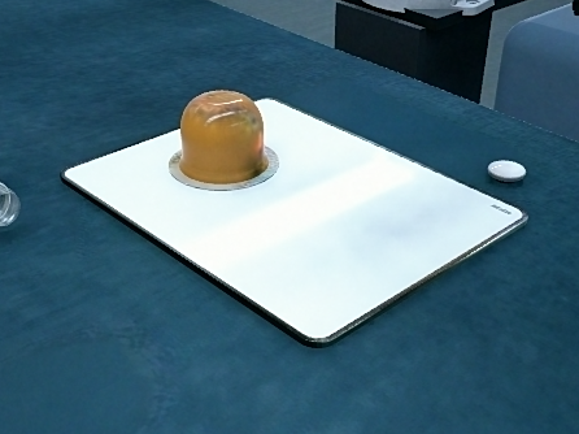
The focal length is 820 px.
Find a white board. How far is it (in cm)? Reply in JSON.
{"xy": [371, 204], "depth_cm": 60.5}
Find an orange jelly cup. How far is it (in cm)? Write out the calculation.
Position in the image: (242, 163)
Endpoints: (223, 91), (223, 190)
Span in the image = 190 − 91 = 99 px
Actual span ≈ 7.8 cm
Distance = focal length × actual span ÷ span in the image = 820 × 7.8 ÷ 99 = 64.6 cm
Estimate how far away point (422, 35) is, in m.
0.956
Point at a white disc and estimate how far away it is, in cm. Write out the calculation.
Position in the image: (516, 173)
Endpoints: (488, 172), (525, 172)
Span in the image = 525 − 488 = 37 px
Actual span ≈ 2.9 cm
Distance = focal length × actual span ÷ span in the image = 820 × 2.9 ÷ 37 = 64.3 cm
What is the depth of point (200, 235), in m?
0.569
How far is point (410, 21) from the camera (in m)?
0.966
